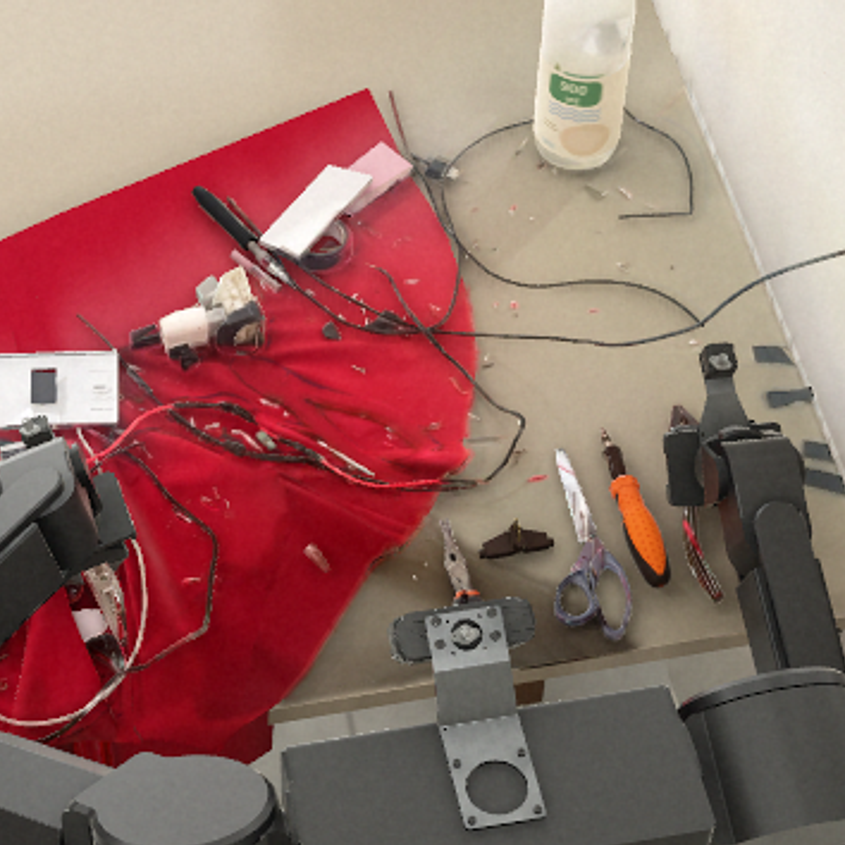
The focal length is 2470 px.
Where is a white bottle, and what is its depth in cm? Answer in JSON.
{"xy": [571, 125], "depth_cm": 243.6}
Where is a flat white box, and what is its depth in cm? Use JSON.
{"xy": [311, 213], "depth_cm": 243.2}
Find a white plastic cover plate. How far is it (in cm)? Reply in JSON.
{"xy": [79, 368], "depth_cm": 233.2}
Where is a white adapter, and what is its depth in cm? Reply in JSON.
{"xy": [173, 325], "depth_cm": 235.9}
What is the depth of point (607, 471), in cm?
225.8
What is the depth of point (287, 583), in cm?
219.5
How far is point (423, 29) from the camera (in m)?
2.629
